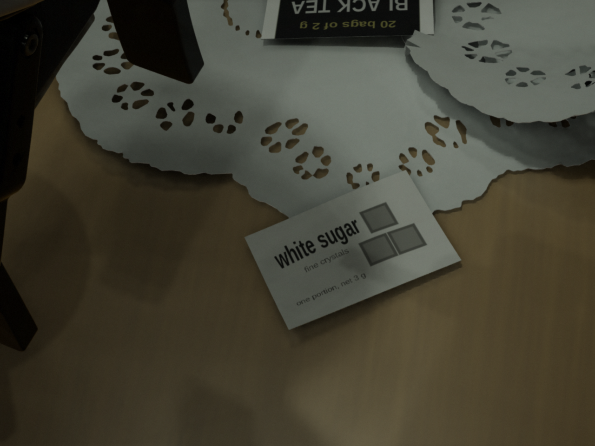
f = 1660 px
Guess how far the white paper packet @ 305,281 is from the lens. Use a full sentence. Answer: The distance between the lens and the white paper packet @ 305,281 is 0.501m.
Distance from camera to the doily @ 544,24: does it exceed 0.96m? Yes or no? Answer: no
Range to point 36,61? Use a full sentence. Answer: The camera's distance to point 36,61 comes out to 0.357m.
Give the depth of point 219,255 relative to the camera. Use a full sentence. Answer: Along the camera's viewing axis, point 219,255 is 0.512m out.
